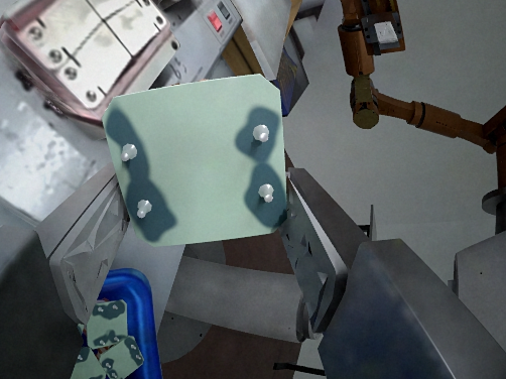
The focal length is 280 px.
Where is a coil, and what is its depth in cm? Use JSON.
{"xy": [206, 139], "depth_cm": 5.4}
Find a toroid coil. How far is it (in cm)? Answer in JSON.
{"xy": [117, 366], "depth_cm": 16.0}
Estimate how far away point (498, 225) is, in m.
0.394
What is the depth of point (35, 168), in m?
0.106
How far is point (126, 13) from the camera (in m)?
0.127
